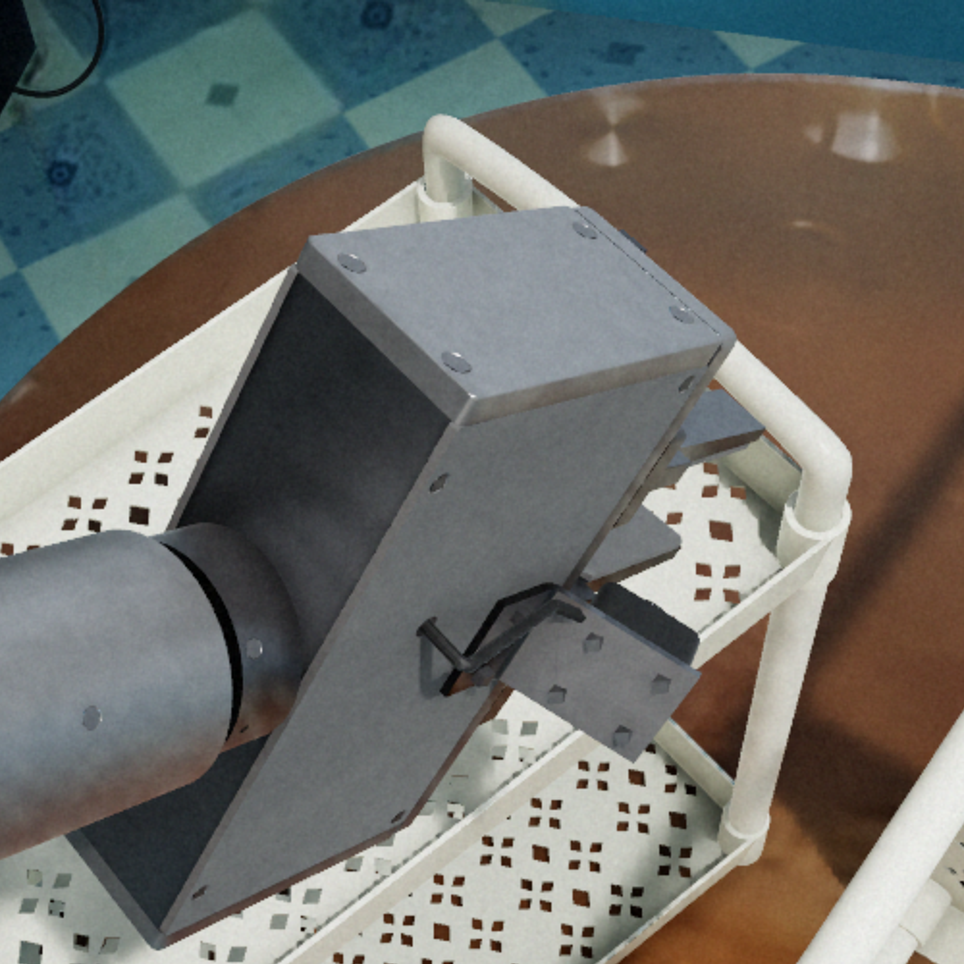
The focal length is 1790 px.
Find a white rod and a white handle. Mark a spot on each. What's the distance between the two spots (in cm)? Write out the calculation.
White rod: pixel (758, 785), depth ≈ 70.9 cm
White handle: pixel (831, 463), depth ≈ 51.8 cm
Offset in the image plane ≈ 12.1 cm
Depth offset = 70.9 − 51.8 = 19.1 cm
Total distance = √(offset in the image plane² + depth offset²) = √(12.1² + 19.1²) = 22.6 cm
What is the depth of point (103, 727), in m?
0.286
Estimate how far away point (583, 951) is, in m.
0.771
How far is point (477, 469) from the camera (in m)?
0.303
